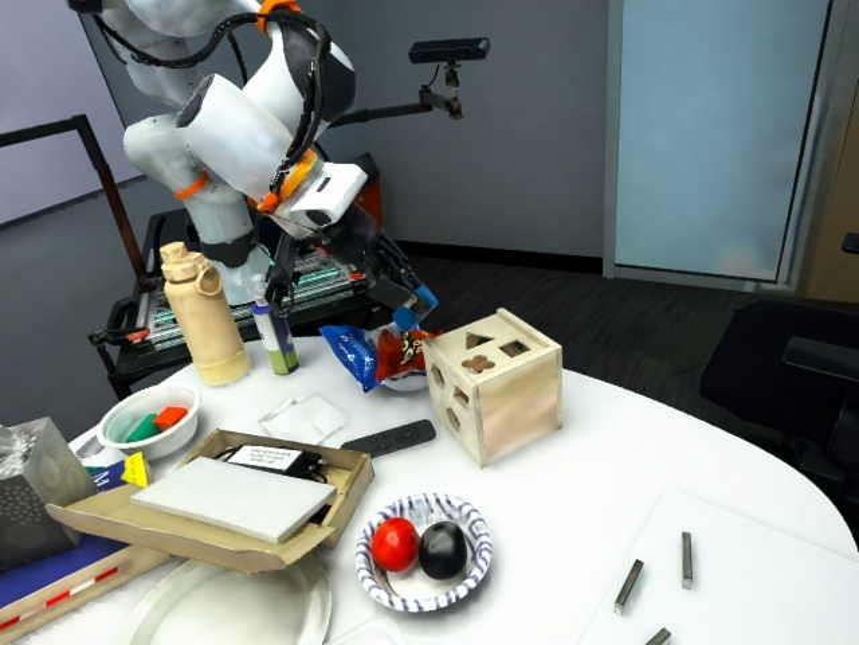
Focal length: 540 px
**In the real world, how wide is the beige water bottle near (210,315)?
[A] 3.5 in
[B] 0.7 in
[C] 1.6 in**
A

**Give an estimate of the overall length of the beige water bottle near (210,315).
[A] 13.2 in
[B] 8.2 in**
B

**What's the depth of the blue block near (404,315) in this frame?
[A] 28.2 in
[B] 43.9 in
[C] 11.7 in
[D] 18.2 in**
A

